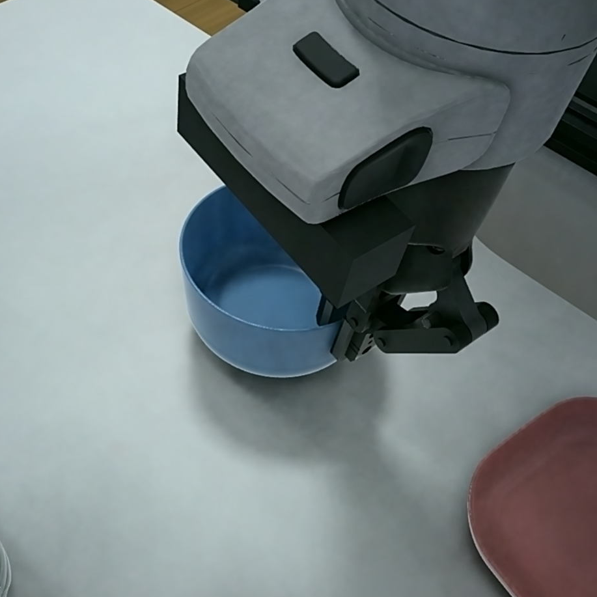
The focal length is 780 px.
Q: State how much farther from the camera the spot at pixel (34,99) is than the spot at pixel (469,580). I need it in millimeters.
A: About 191 mm.
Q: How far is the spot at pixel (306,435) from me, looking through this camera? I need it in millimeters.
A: About 422 mm.
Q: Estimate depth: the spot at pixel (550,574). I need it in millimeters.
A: About 383 mm.
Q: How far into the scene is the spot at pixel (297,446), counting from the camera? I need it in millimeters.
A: About 418 mm.
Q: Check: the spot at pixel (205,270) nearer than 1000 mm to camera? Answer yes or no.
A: Yes.
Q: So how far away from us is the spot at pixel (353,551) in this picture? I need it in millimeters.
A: About 385 mm.
